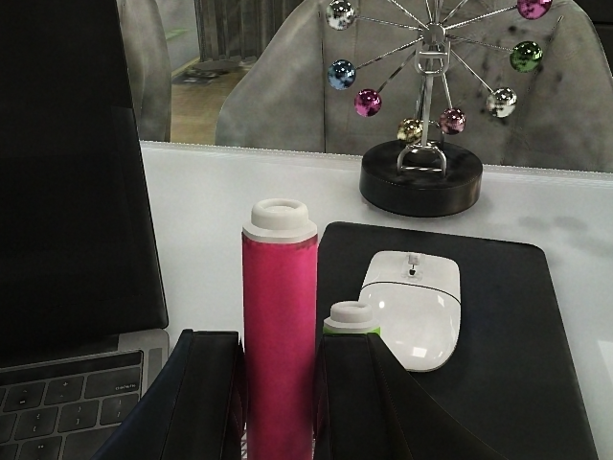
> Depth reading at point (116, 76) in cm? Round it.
It's 25 centimetres away.
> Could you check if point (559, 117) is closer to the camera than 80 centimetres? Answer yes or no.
Yes
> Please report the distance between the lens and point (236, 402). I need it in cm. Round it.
The camera is 10 centimetres from point (236, 402).
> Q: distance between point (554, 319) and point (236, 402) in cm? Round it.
Somewhere around 27 centimetres.
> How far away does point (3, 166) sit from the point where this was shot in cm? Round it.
Roughly 26 centimetres.
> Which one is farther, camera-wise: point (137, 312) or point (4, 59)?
Point (137, 312) is the farther one.
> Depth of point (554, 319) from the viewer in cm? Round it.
Approximately 32 centimetres.
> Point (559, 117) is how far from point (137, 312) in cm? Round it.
Close to 50 centimetres.
